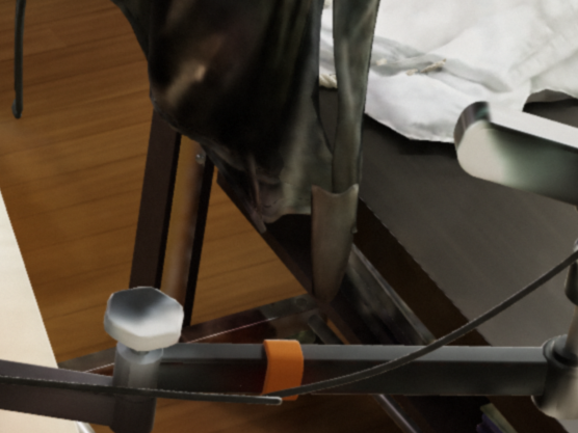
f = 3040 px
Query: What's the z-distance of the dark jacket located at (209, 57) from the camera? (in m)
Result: 2.60 metres
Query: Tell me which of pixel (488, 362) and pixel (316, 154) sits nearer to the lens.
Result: pixel (488, 362)
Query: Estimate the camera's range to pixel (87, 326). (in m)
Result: 3.20 metres
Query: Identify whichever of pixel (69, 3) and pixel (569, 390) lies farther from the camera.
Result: pixel (69, 3)
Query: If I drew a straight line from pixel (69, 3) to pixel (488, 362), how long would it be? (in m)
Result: 2.25 metres
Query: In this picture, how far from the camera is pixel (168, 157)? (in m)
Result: 3.00 metres
